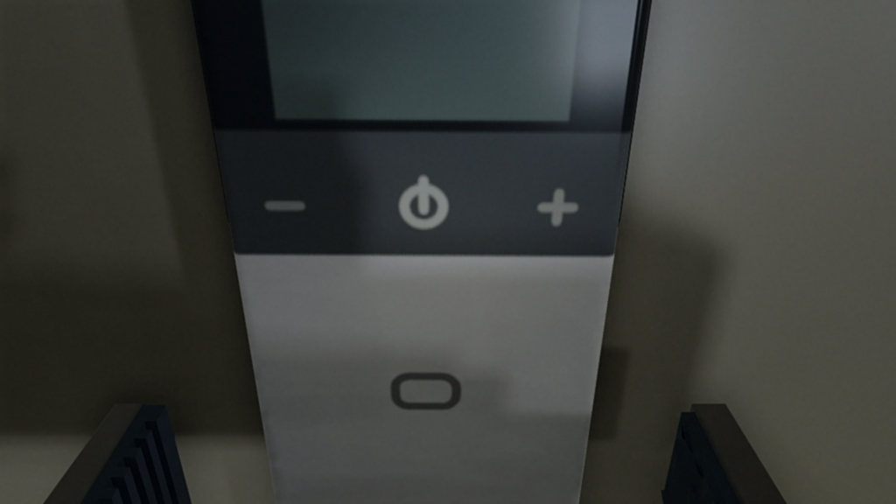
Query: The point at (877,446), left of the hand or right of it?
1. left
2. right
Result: 2. right
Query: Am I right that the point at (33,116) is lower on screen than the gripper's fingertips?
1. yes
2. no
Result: 2. no
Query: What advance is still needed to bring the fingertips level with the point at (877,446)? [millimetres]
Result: 16 millimetres
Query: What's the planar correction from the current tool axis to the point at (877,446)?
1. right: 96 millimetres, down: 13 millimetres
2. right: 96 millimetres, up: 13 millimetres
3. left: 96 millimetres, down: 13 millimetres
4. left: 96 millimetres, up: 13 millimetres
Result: 1. right: 96 millimetres, down: 13 millimetres
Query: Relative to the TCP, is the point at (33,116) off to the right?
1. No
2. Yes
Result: 1. No
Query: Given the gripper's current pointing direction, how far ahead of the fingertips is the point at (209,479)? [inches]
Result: 0.6 inches
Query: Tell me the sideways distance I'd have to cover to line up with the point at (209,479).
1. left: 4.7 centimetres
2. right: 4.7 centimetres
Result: 1. left: 4.7 centimetres
